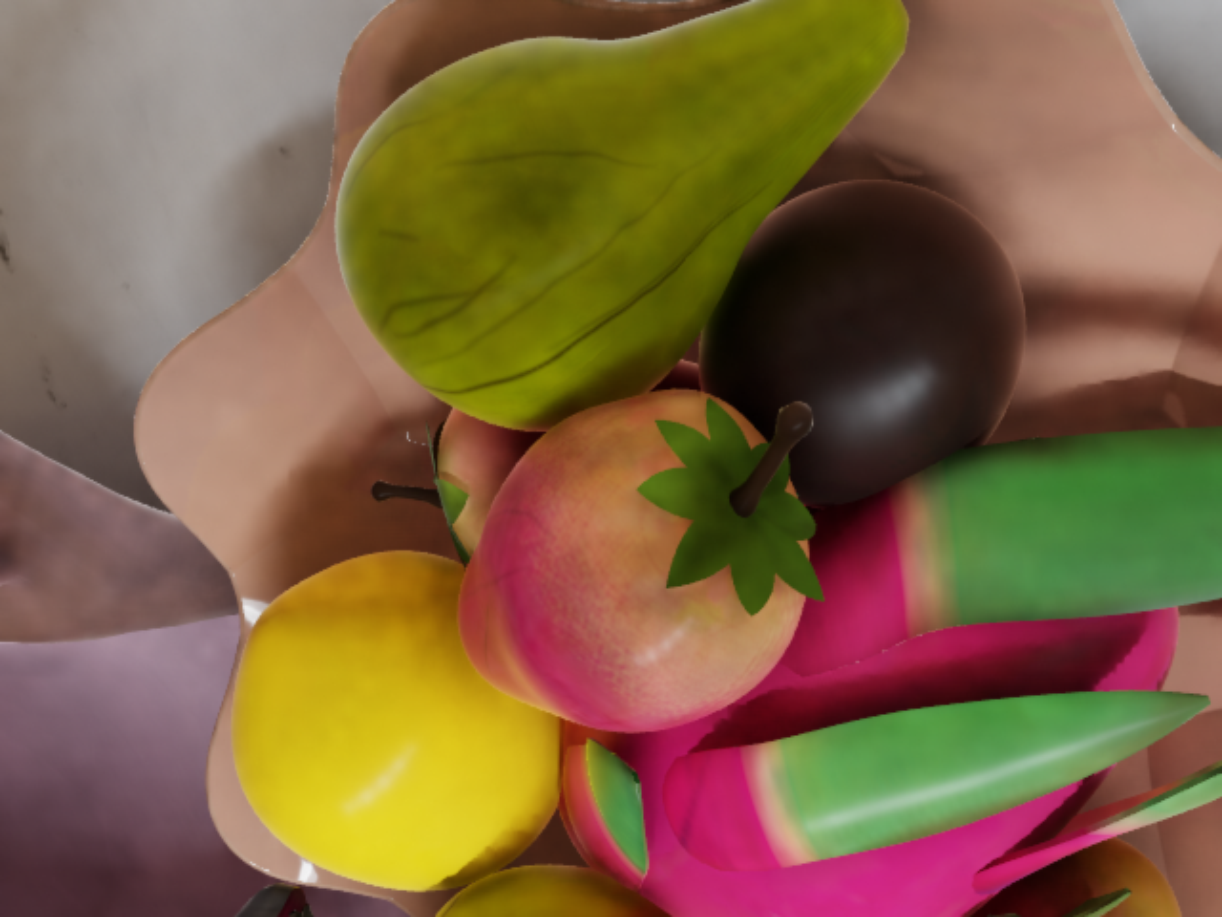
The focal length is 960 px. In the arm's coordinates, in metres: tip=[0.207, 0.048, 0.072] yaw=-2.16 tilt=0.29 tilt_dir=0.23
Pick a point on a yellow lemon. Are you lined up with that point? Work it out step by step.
Yellow lemon: pixel (428, 774)
Where the gripper would land: (720, 705)
Error right in the image ≈ -0.054 m
Error up in the image ≈ -0.029 m
Image right, in the arm's axes = (cos(yaw), sin(yaw)) = (cos(-2.16), sin(-2.16)) = (-0.556, -0.831)
Image up, in the arm's axes = (-sin(yaw), cos(yaw)) = (0.831, -0.556)
Move = error right × image right + error up × image up = -0.054 × (-0.556, -0.831) + (-0.029) × (0.831, -0.556) = (0.006, 0.061) m
Goal = tip + move = (0.207, 0.048) + (0.006, 0.061) = (0.213, 0.109) m
Length of the move = √(0.006² + 0.061²) = 0.061 m
Lined up (within 0.02 m)? 0.061 ≥ 0.02, so no
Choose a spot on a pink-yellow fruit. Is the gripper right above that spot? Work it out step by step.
Pink-yellow fruit: pixel (690, 591)
Where the gripper would land: (720, 705)
Error right in the image ≈ -0.004 m
Error up in the image ≈ 0.022 m
Image right, in the arm's axes = (cos(yaw), sin(yaw)) = (cos(-2.16), sin(-2.16)) = (-0.556, -0.831)
Image up, in the arm's axes = (-sin(yaw), cos(yaw)) = (0.831, -0.556)
Move = error right × image right + error up × image up = -0.004 × (-0.556, -0.831) + 0.022 × (0.831, -0.556) = (0.021, -0.009) m
Goal = tip + move = (0.207, 0.048) + (0.021, -0.009) = (0.228, 0.039) m
Length of the move = √(0.021² + (-0.009)²) = 0.023 m
Lined up (within 0.02 m)? 0.023 ≥ 0.02, so no
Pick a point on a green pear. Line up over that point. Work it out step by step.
Green pear: pixel (491, 182)
Where the gripper would land: (720, 705)
Error right in the image ≈ -0.036 m
Error up in the image ≈ 0.076 m
Image right, in the arm's axes = (cos(yaw), sin(yaw)) = (cos(-2.16), sin(-2.16)) = (-0.556, -0.831)
Image up, in the arm's axes = (-sin(yaw), cos(yaw)) = (0.831, -0.556)
Move = error right × image right + error up × image up = -0.036 × (-0.556, -0.831) + 0.076 × (0.831, -0.556) = (0.083, -0.012) m
Goal = tip + move = (0.207, 0.048) + (0.083, -0.012) = (0.290, 0.036) m
Length of the move = √(0.083² + (-0.012)²) = 0.084 m
Already lined up (within 0.02 m)? 0.084 ≥ 0.02, so no
